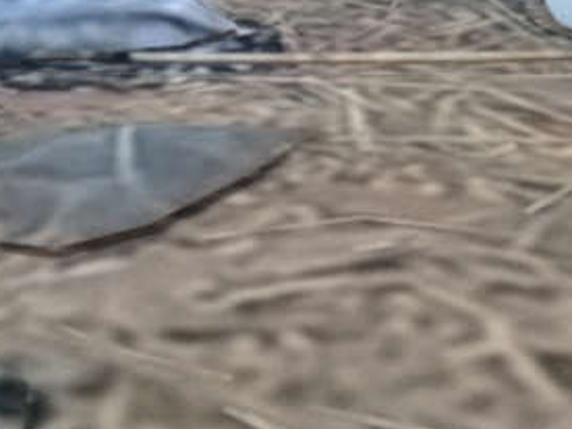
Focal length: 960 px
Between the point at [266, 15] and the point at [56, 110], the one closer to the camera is the point at [56, 110].
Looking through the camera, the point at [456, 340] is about 9.2 inches away.
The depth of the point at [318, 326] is 9.4 inches.
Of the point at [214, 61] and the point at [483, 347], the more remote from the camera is the point at [214, 61].
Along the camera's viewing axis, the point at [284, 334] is 9.2 inches out.
